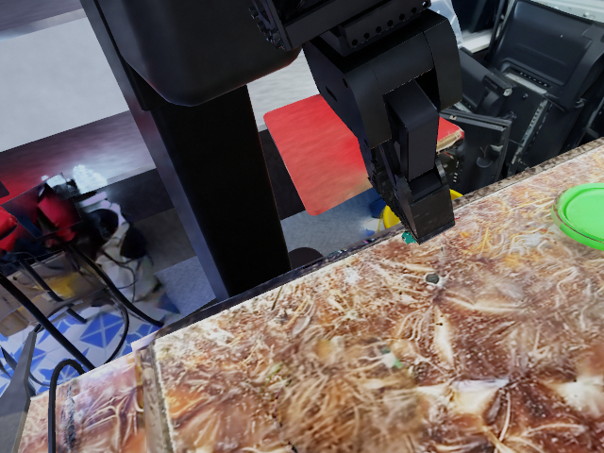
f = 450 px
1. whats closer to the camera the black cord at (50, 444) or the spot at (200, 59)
The black cord at (50, 444)
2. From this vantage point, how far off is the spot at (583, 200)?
371 mm
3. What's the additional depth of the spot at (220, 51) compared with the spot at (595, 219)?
70 mm
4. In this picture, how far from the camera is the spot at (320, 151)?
1057 mm
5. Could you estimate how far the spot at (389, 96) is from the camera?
228 mm
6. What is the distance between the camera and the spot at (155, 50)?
403 mm
